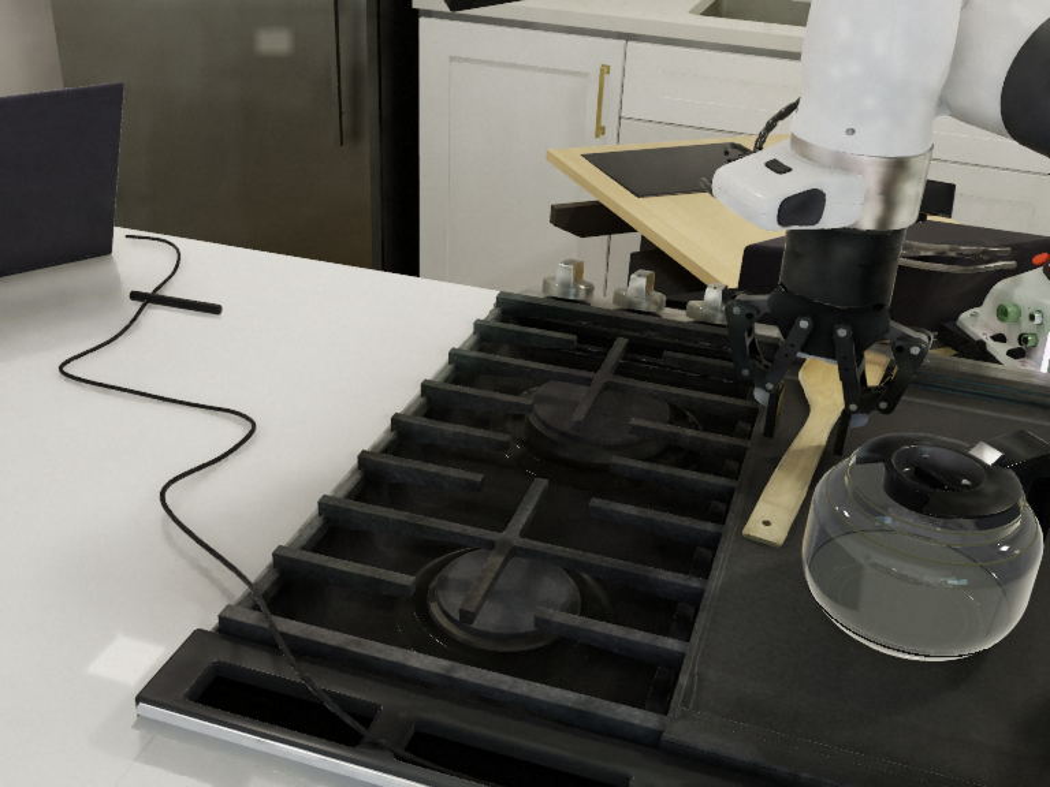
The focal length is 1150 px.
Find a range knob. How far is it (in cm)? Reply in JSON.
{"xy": [574, 282], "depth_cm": 111.0}
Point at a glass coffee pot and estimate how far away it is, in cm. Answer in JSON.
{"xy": [898, 585], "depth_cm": 60.9}
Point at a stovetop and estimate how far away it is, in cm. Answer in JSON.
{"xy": [643, 731], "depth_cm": 59.0}
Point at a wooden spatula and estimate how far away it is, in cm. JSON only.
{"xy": [774, 515], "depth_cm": 76.1}
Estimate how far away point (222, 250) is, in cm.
118.6
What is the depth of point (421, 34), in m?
2.478
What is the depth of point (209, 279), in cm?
112.2
